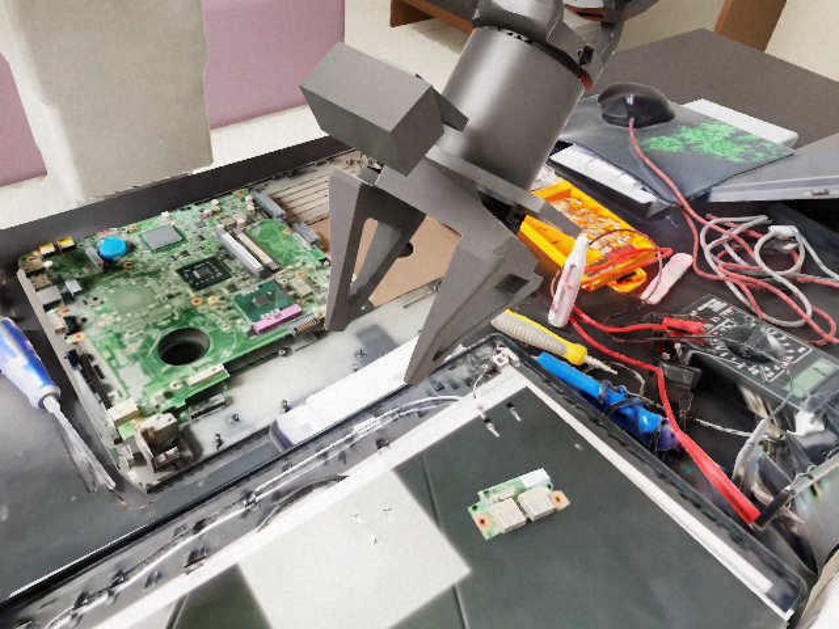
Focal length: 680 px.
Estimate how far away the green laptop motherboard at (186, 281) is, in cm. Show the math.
Real size ≈ 19.5 cm
Edge pixels: (79, 345), (285, 224)
Apparent size = √((285 - 79)² + (345 - 224)²) = 239 px
Depth = focal length × real size / apparent size = 680 × 19.5 / 239 = 55.5 cm
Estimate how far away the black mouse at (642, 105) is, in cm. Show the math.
Real size ≈ 8.2 cm
Edge pixels: (597, 105), (672, 105)
Apparent size = 672 - 597 = 75 px
Depth = focal length × real size / apparent size = 680 × 8.2 / 75 = 74.3 cm
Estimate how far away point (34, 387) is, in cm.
44.0
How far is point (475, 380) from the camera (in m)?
0.441
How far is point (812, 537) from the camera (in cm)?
41.5
